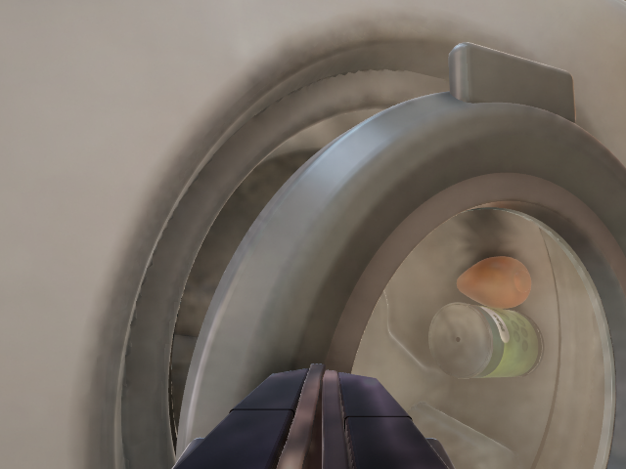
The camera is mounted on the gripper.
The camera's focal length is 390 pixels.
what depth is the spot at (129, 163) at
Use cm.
Around 9.6 cm
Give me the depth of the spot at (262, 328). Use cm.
Around 9.0 cm
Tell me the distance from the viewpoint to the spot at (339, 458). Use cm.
Around 4.9 cm
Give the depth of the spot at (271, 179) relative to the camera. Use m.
Around 0.238 m
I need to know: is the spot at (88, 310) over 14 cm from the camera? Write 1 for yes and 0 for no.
0
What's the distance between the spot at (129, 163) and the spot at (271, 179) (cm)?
Around 14.5 cm
